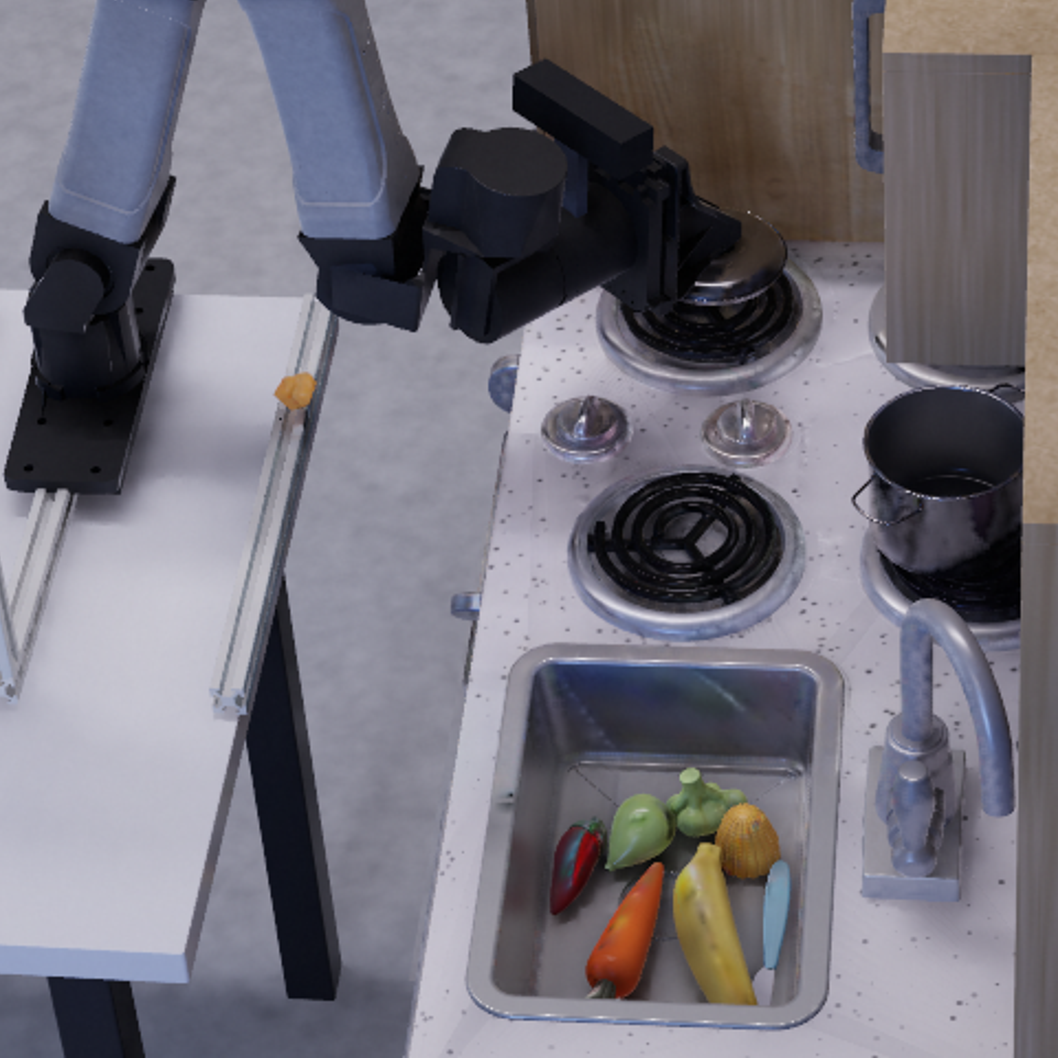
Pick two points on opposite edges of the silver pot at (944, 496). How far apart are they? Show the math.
Actual span ≈ 11.1 cm
Opposite edges: (935, 578), (939, 384)
Apparent span = √((939 - 935)² + (578 - 384)²) = 194 px
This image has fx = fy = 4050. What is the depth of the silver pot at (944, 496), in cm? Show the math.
Depth = focal length · actual span / apparent span = 4050 · 11.1 / 194 = 231.7 cm
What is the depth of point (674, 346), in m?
2.420
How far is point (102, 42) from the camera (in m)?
2.227
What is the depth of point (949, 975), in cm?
206.5
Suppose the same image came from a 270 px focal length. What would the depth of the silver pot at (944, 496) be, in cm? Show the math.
Depth = focal length · actual span / apparent span = 270 · 11.1 / 194 = 15.4 cm
